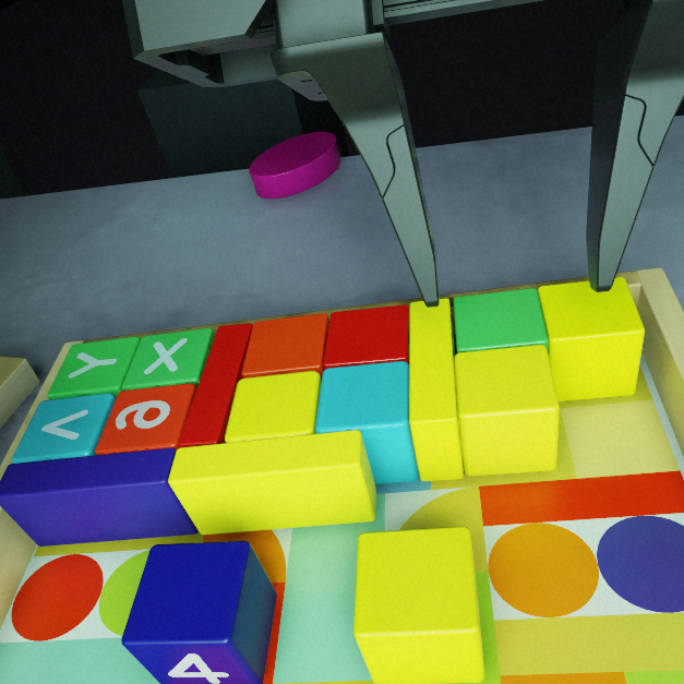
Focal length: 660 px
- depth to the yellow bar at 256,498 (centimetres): 20.0
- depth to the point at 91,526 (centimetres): 21.5
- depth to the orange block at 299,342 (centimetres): 23.6
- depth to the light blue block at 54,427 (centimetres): 22.7
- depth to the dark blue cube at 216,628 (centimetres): 15.7
